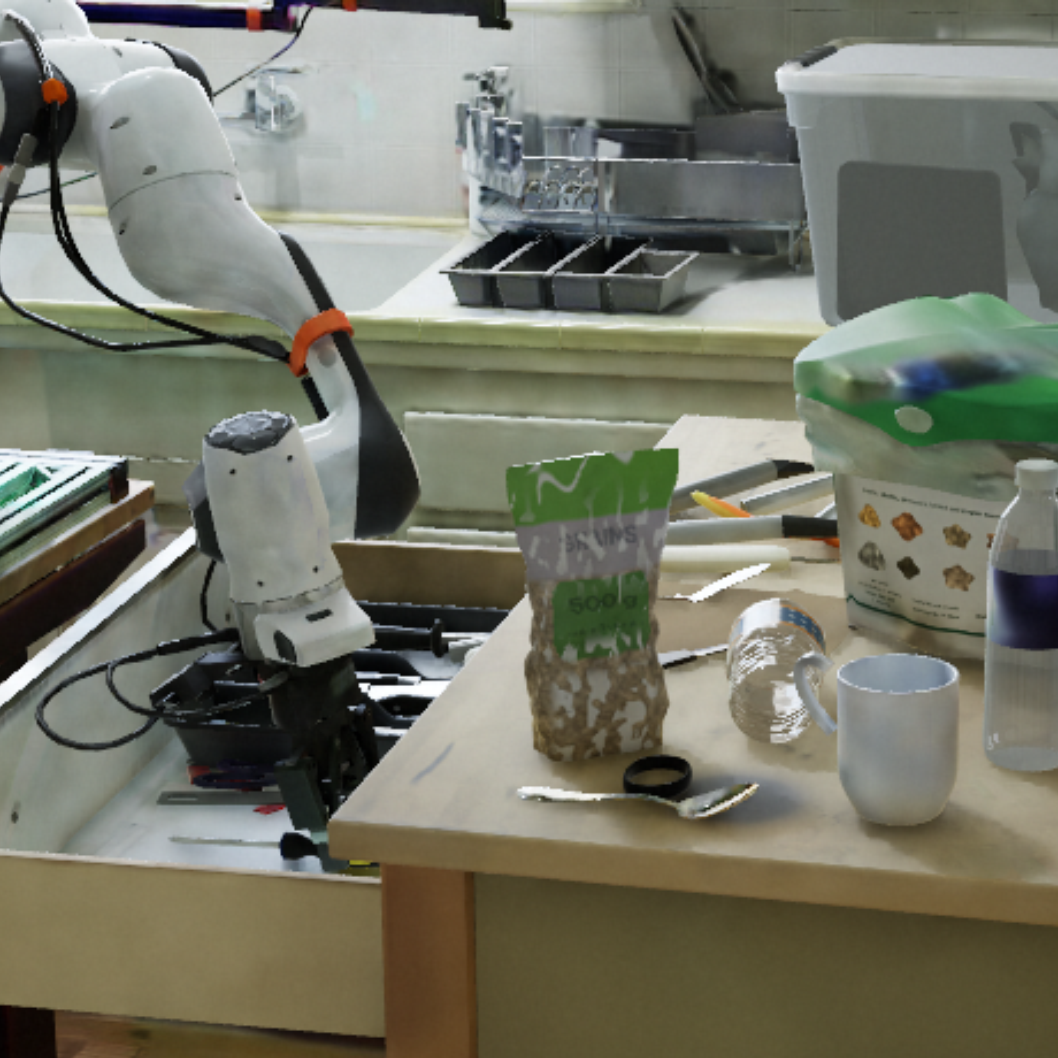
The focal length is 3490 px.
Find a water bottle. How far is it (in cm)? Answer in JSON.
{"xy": [1045, 631], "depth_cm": 237.0}
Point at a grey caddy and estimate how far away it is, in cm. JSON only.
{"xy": [633, 267], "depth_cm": 382.9}
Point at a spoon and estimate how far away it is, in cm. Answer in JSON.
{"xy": [721, 803], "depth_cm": 233.5}
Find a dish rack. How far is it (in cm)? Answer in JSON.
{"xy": [750, 198], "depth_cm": 389.5}
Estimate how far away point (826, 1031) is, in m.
2.347
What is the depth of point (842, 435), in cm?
262.3
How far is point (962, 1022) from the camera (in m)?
2.320
